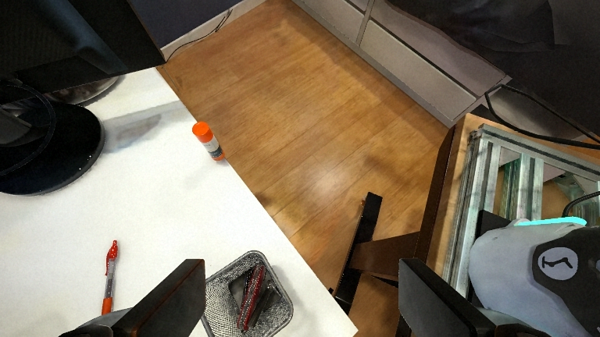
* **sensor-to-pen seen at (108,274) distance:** 14.5 inches.
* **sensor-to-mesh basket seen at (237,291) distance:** 14.8 inches.
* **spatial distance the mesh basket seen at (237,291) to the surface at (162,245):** 6.1 inches.
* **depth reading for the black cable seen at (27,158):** 15.9 inches.
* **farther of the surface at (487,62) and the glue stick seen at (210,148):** The surface at (487,62).
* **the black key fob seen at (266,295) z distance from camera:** 13.7 inches.
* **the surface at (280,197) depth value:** 46.8 inches.
